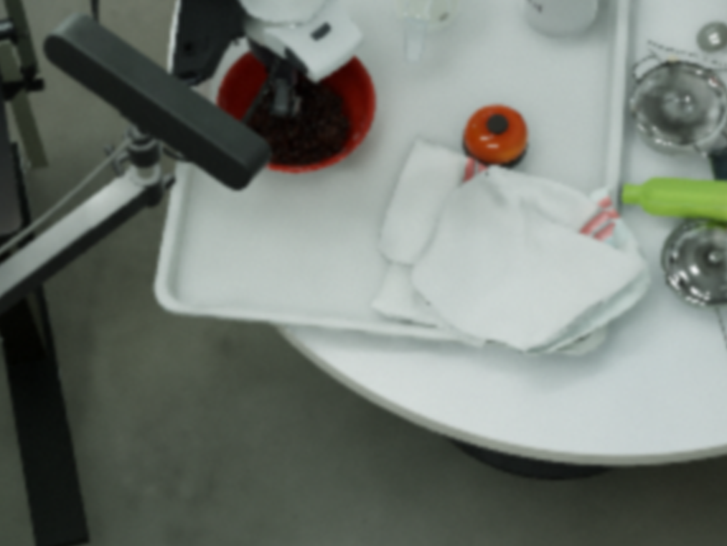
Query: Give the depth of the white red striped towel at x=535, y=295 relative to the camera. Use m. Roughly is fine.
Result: 2.1 m.
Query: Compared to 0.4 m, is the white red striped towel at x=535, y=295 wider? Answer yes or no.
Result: No.
